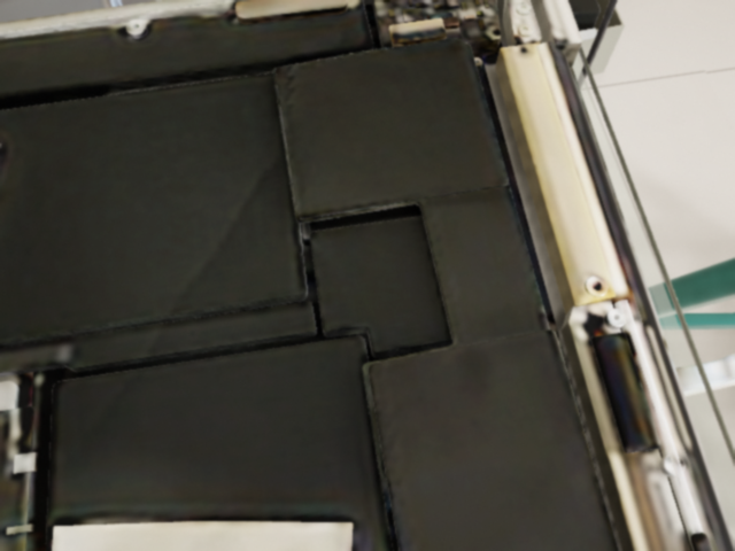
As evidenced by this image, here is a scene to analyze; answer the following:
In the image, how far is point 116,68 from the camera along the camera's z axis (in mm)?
170

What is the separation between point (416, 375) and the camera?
0.132 metres

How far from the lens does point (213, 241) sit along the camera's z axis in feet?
0.491

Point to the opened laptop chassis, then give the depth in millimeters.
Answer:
[528,487], 123 millimeters

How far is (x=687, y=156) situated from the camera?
119.8cm

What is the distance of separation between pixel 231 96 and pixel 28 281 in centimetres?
6.3

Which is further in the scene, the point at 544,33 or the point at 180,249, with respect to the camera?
the point at 544,33

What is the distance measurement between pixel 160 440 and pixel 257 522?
0.082 feet

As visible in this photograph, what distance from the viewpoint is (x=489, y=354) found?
0.134 metres

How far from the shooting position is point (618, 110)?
1.239 m

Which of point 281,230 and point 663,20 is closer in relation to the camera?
point 281,230

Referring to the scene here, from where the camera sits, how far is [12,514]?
129mm

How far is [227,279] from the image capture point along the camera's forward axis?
0.479 ft

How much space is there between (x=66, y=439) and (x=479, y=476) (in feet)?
0.259

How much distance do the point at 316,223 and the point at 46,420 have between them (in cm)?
7.0

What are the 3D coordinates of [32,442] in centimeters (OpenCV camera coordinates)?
(-6.6, 3.3, 13.5)

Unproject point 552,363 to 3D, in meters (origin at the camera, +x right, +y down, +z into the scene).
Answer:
(0.036, 0.017, 0.132)

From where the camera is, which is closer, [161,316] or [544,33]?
[161,316]
